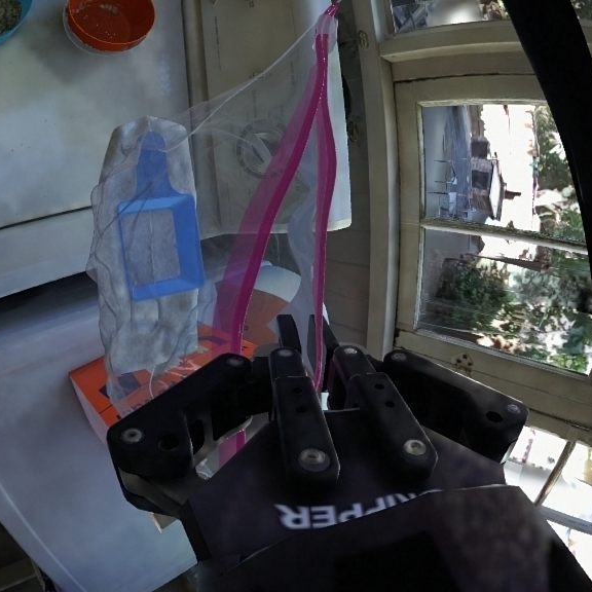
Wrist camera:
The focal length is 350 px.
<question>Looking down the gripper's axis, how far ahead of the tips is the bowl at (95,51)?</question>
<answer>About 0.261m along the axis.</answer>
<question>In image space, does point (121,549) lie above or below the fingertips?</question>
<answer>Point (121,549) appears below the fingertips in the photo.</answer>
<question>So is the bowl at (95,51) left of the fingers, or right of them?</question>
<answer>Left, I think.</answer>
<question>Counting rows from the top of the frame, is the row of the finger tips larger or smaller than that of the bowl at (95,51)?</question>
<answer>The row number is larger for the finger tips.</answer>
